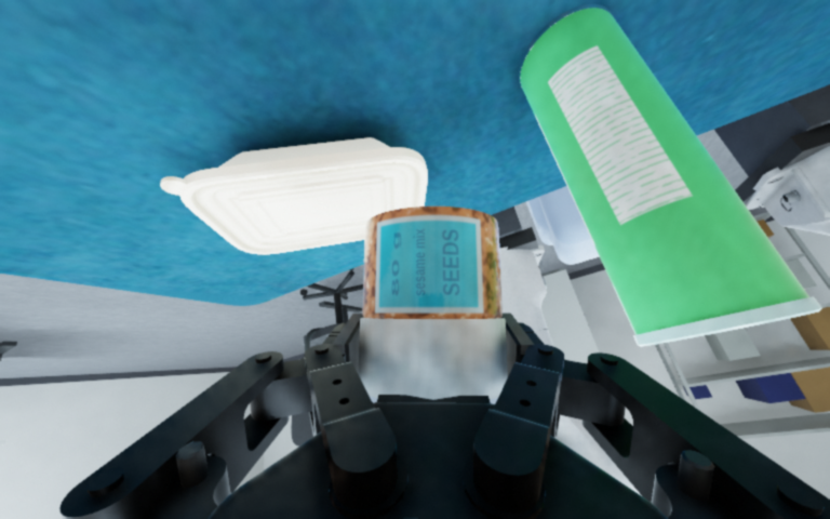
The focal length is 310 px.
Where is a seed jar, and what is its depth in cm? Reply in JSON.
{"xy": [464, 262], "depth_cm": 11.6}
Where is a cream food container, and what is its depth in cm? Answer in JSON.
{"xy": [370, 181], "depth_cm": 24.6}
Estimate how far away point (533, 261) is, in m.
0.53
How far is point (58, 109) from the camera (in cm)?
19.3
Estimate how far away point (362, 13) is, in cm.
17.6
